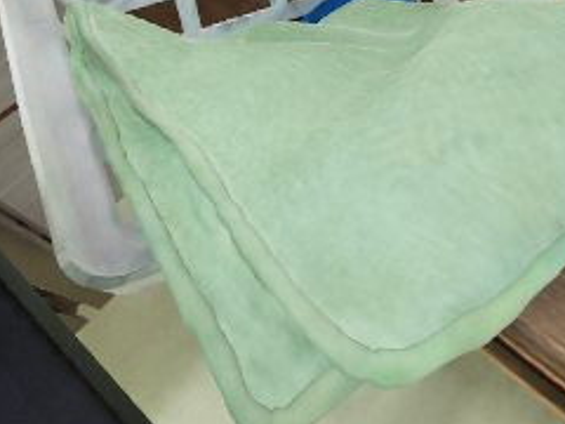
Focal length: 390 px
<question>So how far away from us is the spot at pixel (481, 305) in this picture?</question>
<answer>0.041 meters</answer>
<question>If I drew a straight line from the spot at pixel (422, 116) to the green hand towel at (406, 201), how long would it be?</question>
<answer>0.014 meters</answer>
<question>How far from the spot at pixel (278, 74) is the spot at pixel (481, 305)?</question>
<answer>0.042 meters</answer>
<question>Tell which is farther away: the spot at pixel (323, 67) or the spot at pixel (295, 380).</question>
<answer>the spot at pixel (323, 67)</answer>
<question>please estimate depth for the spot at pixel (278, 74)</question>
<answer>0.061 meters</answer>
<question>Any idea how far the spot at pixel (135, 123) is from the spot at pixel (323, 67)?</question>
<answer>0.033 meters</answer>
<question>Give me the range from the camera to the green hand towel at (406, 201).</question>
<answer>0.045 meters</answer>
